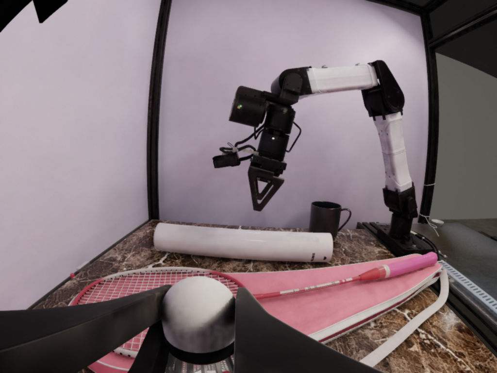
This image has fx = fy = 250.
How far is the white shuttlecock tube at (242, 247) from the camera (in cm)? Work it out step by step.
Physical size ≈ 6.3 cm
Opposite edges: (242, 258), (244, 229)
Apparent size = sqrt((244 - 242)^2 + (258 - 229)^2) = 29 px
Depth = focal length * physical size / apparent size = 250 * 6.3 / 29 = 54.3 cm
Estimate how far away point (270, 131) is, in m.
0.473
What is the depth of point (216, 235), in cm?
51.1
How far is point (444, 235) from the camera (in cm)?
63.7
